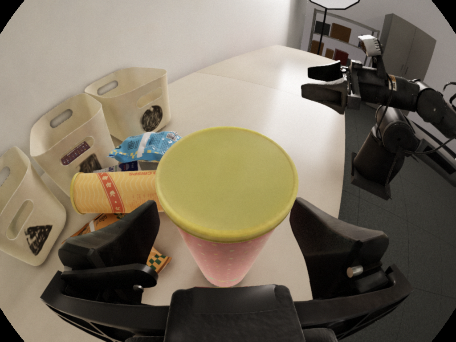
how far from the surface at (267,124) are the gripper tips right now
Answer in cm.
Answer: ~40.8cm.
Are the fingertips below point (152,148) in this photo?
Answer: Yes.
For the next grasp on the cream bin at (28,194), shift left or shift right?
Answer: Left.
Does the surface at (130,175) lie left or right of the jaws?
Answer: Left.
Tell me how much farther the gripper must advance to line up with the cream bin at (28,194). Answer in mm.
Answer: ~47mm.
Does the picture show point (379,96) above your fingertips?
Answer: Yes.
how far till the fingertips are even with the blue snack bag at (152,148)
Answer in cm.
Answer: ~17.9cm.
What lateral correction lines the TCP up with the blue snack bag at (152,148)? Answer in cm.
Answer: Left by 11.6cm.
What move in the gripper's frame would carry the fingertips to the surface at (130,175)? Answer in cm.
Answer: Left by 13.7cm / down by 2.6cm / forward by 12.6cm.
